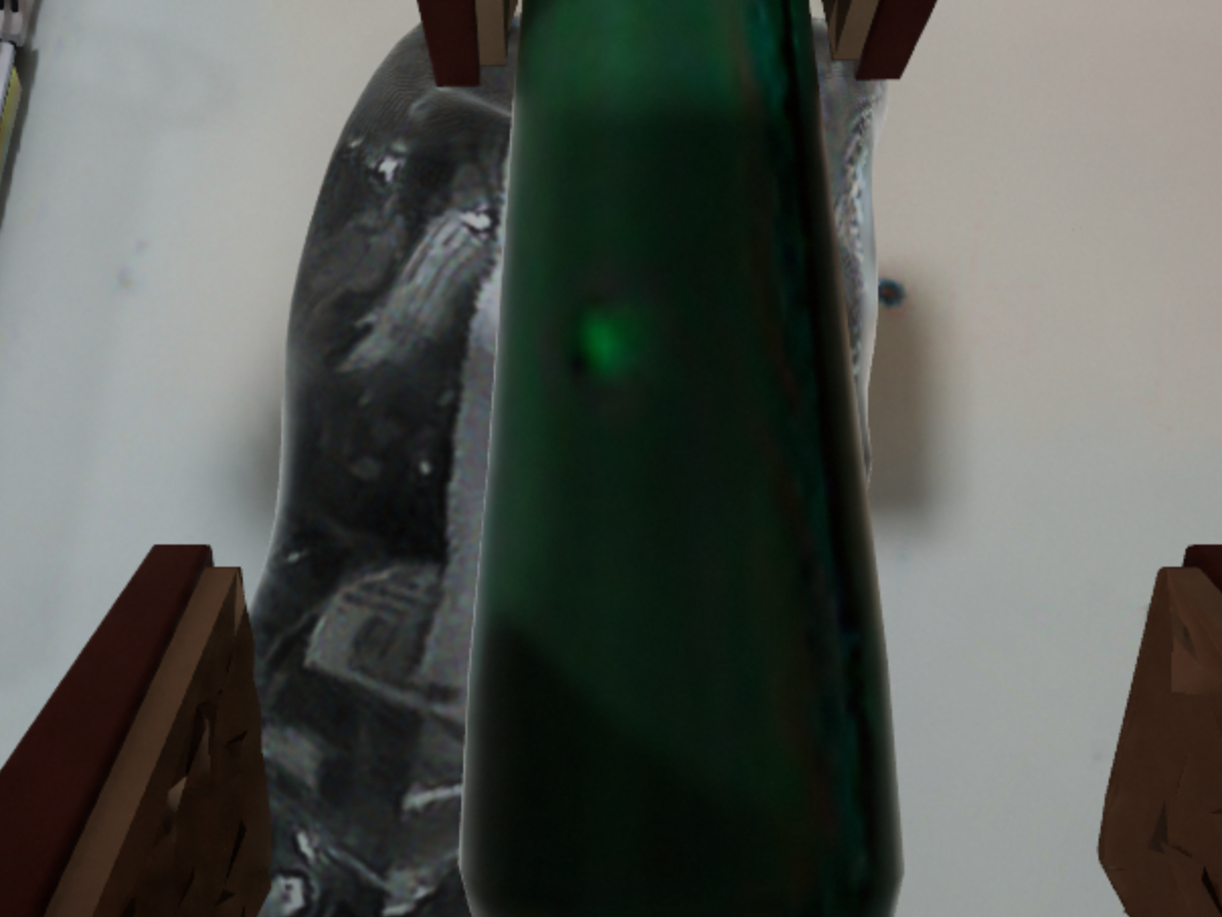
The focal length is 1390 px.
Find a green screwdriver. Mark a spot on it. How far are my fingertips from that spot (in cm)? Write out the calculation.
Where the fingertips would meet: pixel (691, 715), depth ≈ 8.8 cm
Green screwdriver: pixel (607, 851), depth ≈ 8.8 cm
Forward = object depth - fingertip depth = 8.8 - 8.8 = 0.0 cm
Right of the fingertips ≈ -0.5 cm
Down from the fingertips ≈ 0.9 cm
Distance = sqrt(forward^2 + right^2 + down^2) = sqrt(0.0^2 + (-0.5)^2 + 0.9^2) = 1.0 cm
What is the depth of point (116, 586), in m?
0.331
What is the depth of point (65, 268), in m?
0.344
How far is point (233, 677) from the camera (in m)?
0.079
